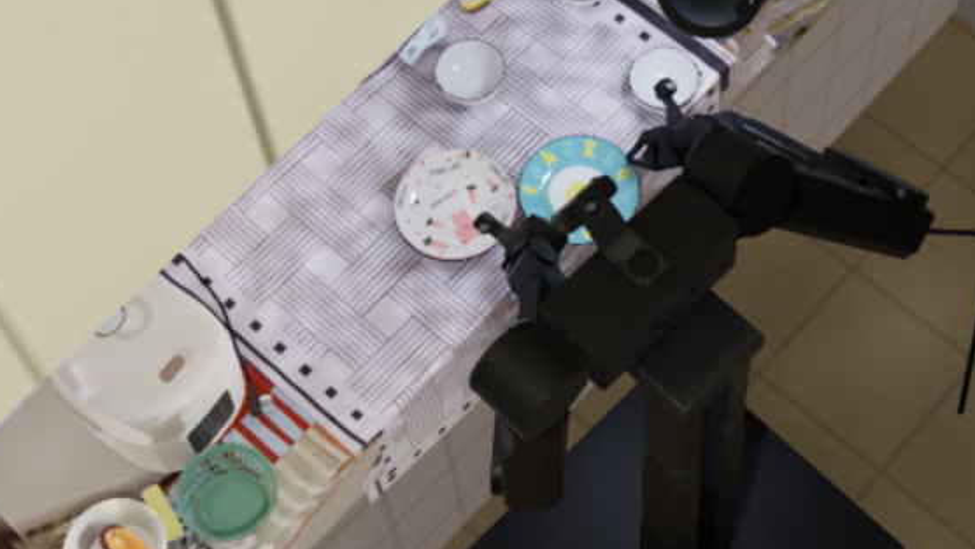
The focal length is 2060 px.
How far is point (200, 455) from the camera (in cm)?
307.3
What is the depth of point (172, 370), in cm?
299.1
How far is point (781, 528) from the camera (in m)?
3.629
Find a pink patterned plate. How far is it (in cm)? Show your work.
Location: (477, 179)
Edges: (392, 204), (515, 204)
Size in the image = 515 - 392 = 123 px
True size ≈ 19.7 cm
Depth = focal length × true size / size in the image = 2060 × 19.7 / 123 = 329.9 cm
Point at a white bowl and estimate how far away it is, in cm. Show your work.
Location: (474, 83)
Edges: (434, 71), (504, 71)
Size in the image = 504 - 434 = 70 px
True size ≈ 11.6 cm
Depth = focal length × true size / size in the image = 2060 × 11.6 / 70 = 341.4 cm
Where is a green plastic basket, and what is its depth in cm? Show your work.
Location: (232, 520)
Edges: (175, 491), (276, 491)
Size in the image = 276 - 175 = 101 px
True size ≈ 14.9 cm
Depth = focal length × true size / size in the image = 2060 × 14.9 / 101 = 303.9 cm
